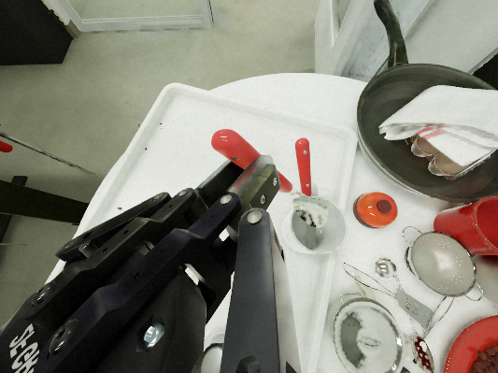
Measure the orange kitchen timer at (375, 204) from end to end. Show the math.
Real size ≈ 6.7 cm
Edge pixels: (375, 191), (375, 228)
Apparent size = 228 - 191 = 37 px
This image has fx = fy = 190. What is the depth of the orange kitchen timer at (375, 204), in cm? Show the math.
Depth = focal length · real size / apparent size = 190 · 6.7 / 37 = 34.4 cm
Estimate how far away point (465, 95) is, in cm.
36.1
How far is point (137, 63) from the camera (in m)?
1.512
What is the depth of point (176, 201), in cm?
9.6
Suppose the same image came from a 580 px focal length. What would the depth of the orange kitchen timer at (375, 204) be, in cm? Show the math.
Depth = focal length · real size / apparent size = 580 · 6.7 / 37 = 105.0 cm
